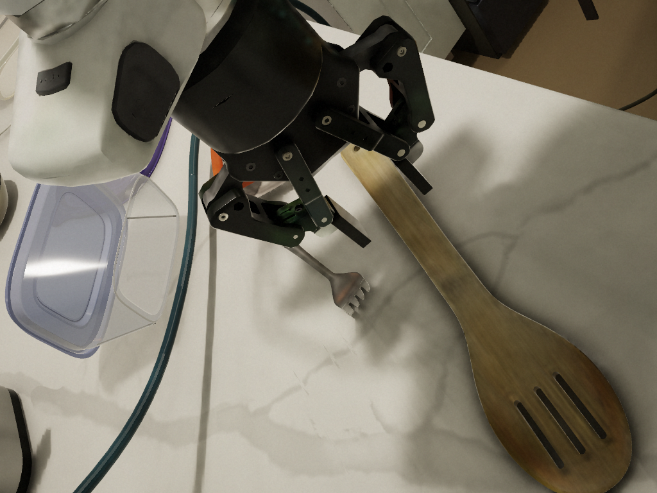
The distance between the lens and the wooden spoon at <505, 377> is 33.8 cm.
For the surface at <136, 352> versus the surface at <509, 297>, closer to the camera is the surface at <509, 297>.
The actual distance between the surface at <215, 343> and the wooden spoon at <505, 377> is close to 23.2 cm.
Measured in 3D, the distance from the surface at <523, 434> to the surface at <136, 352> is 33.6 cm.
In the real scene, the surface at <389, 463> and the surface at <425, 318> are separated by 8.7 cm, point to point.
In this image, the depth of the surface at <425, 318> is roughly 38.9 cm.
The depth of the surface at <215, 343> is 48.4 cm.
